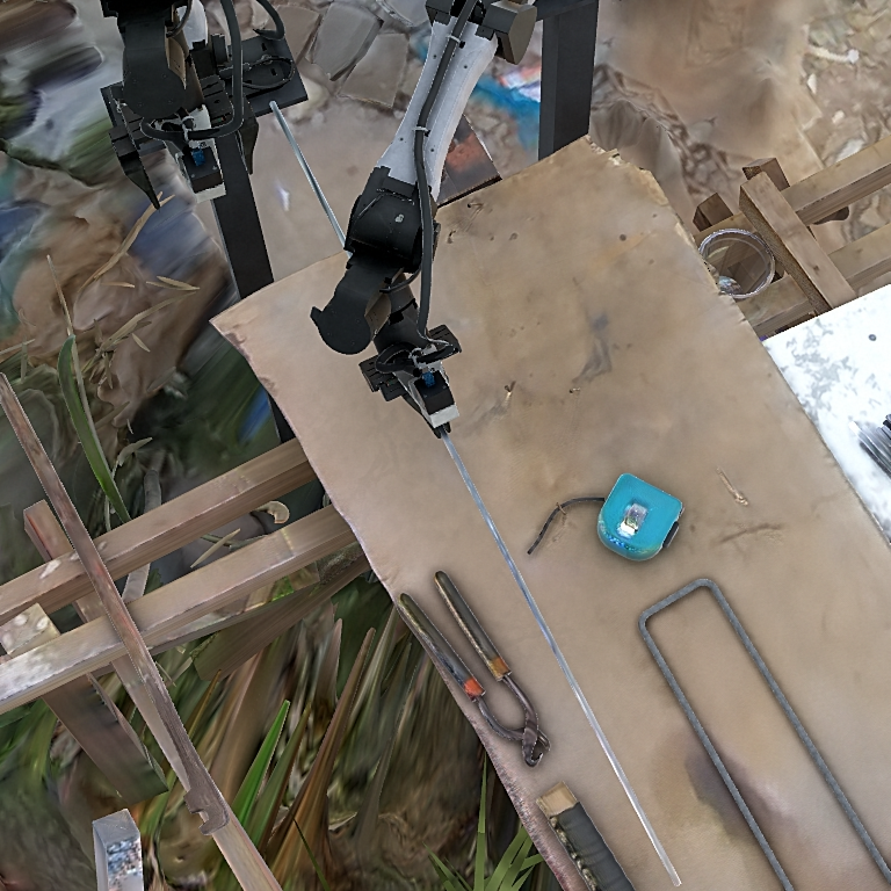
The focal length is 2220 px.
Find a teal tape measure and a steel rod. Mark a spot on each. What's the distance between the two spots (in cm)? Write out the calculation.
Teal tape measure: pixel (630, 535), depth: about 235.4 cm
Steel rod: pixel (563, 666), depth: about 224.6 cm
Offset across the image: about 14.9 cm
Depth offset = 235.4 - 224.6 = 10.8 cm
Straight-line distance = sqrt(offset across the image^2 + depth offset^2) = sqrt(14.9^2 + 10.8^2) = 18.4 cm
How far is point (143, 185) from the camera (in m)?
2.154
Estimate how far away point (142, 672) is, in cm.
242.2
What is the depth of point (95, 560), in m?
2.456
